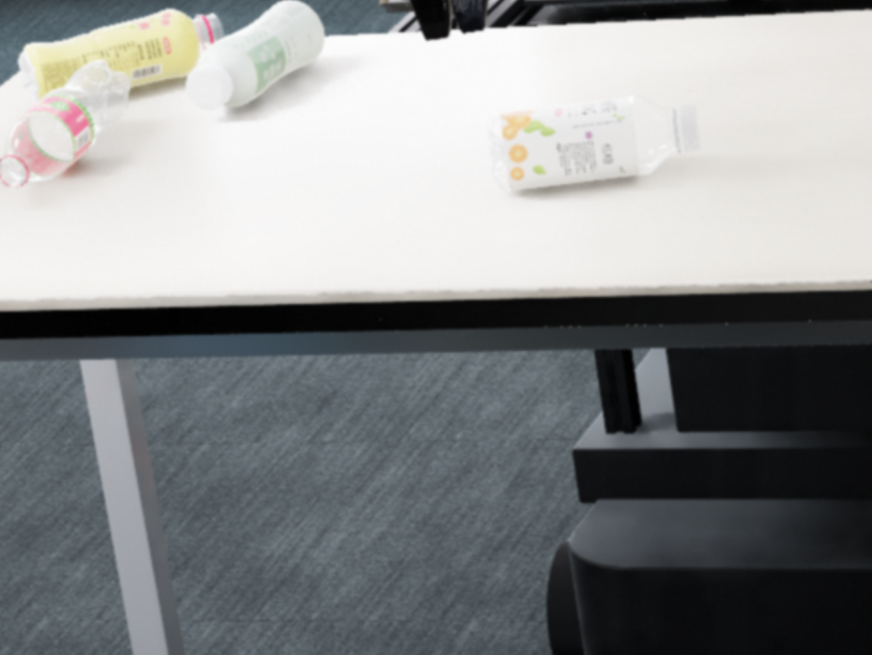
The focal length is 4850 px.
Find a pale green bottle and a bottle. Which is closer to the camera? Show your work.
Pale green bottle: pixel (276, 37), depth ≈ 445.5 cm
Bottle: pixel (637, 130), depth ≈ 403.1 cm
Comparison: 403.1 < 445.5
Closer to the camera: bottle
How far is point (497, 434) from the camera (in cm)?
562.8
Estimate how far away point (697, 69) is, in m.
4.31
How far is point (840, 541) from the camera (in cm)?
470.6
